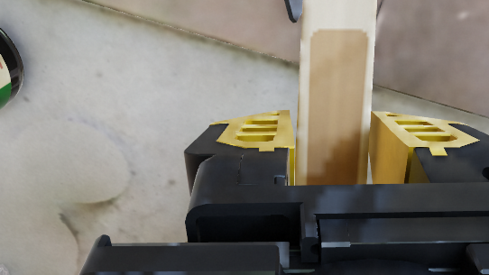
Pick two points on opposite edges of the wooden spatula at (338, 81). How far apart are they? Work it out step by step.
True span ≈ 2.4 cm
Opposite edges: (298, 79), (372, 83)
Span in pixels = √((372 − 298)² + (83 − 79)²) = 74 px
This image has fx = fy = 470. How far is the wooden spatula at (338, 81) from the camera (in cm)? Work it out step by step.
Distance = focal length × true span / span in pixels = 470 × 2.4 / 74 = 15.2 cm
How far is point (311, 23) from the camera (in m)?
0.146
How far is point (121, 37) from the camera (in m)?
0.398
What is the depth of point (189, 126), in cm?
43.0
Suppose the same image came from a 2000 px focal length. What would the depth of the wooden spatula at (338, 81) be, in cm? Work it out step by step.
Distance = focal length × true span / span in pixels = 2000 × 2.4 / 74 = 64.9 cm
